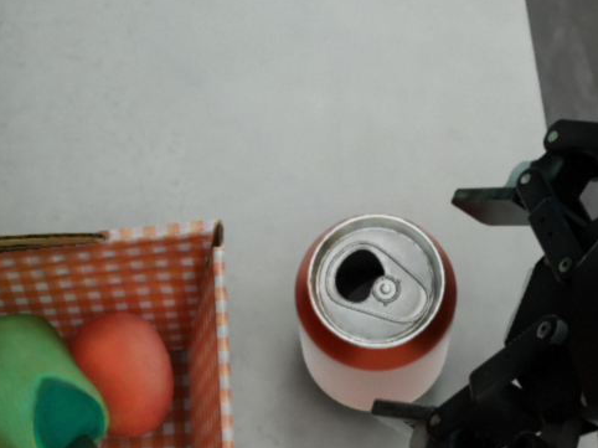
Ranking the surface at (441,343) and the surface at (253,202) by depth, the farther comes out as the surface at (253,202).
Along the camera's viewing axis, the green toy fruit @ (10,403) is 738 mm out.
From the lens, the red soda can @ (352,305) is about 707 mm away.
